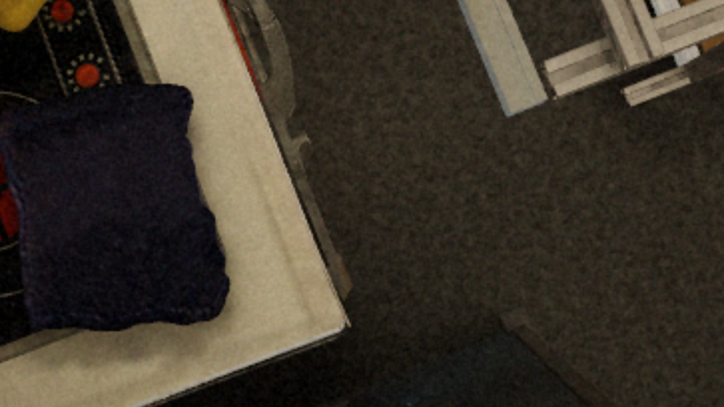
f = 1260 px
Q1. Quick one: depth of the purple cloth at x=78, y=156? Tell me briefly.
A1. 0.63 metres, roughly.

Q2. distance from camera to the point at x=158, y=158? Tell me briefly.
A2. About 0.63 metres.

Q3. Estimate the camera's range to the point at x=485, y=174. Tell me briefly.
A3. Depth: 1.33 metres.

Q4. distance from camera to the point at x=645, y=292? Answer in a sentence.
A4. I'd say 1.33 metres.

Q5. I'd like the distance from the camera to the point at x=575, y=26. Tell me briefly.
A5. Estimated at 1.34 metres.

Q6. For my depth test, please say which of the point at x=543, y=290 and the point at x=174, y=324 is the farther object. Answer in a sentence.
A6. The more distant is the point at x=543, y=290.

